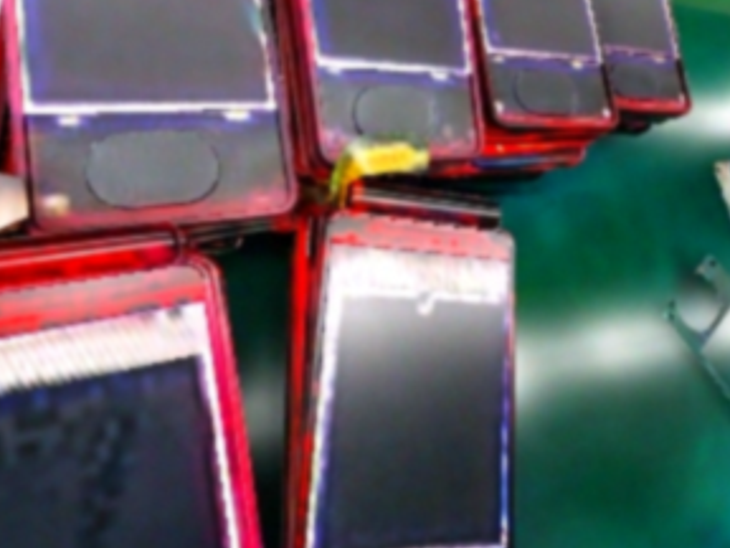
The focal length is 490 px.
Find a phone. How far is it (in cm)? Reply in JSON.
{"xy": [391, 523], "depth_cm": 11.2}
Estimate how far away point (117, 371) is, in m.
0.091
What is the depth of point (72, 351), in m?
0.089
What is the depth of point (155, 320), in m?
0.094
